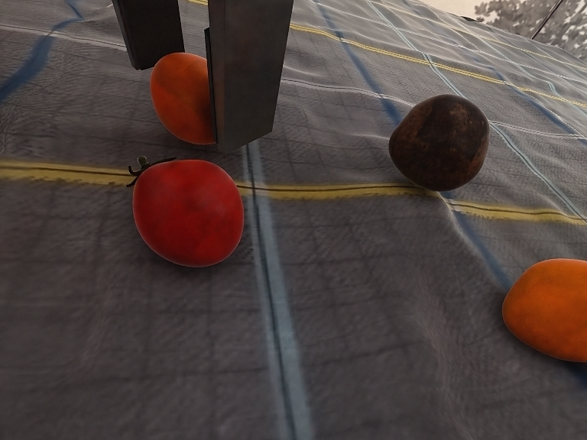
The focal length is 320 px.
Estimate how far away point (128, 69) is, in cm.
17.4
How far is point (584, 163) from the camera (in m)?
0.270
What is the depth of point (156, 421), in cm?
7.3
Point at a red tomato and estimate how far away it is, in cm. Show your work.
Position in the image: (192, 227)
Endpoints: (133, 210), (243, 213)
Size in the image = √((243 − 133)² + (213 − 210)²) = 110 px
Actual size ≈ 2.9 cm
Distance from the camera = focal length × actual size / size in the image = 320 × 2.9 / 110 = 8.4 cm
